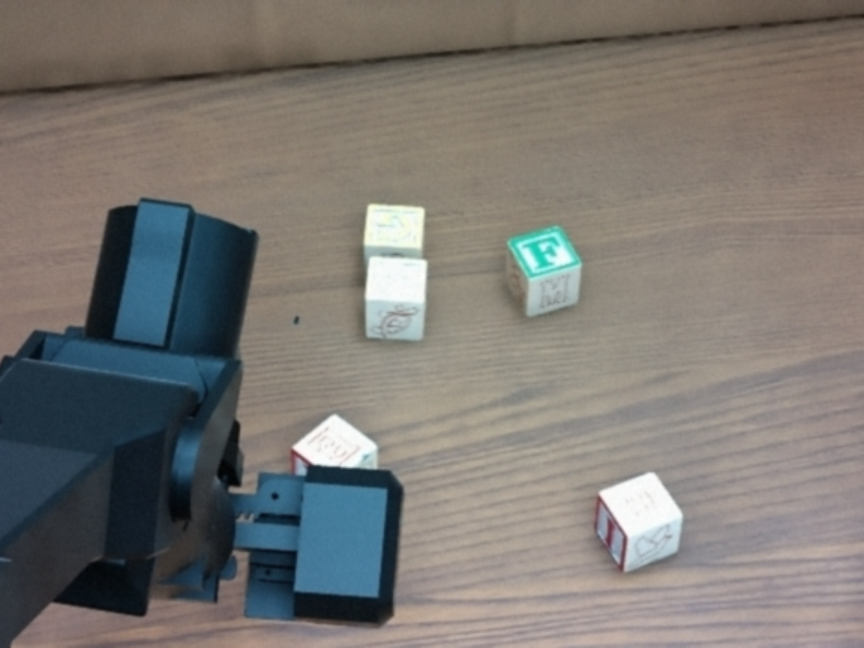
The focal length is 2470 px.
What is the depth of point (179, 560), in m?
0.905
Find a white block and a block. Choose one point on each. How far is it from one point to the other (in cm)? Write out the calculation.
White block: at (639, 530), depth ~ 115.8 cm
Block: at (401, 284), depth ~ 126.1 cm
Offset across the image ~ 16.4 cm
Depth offset = 126.1 - 115.8 = 10.3 cm
Straight-line distance = sqrt(offset across the image**2 + depth offset**2) = sqrt(16.4**2 + 10.3**2) = 19.4 cm
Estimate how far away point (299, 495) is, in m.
0.992
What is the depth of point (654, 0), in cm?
141.7
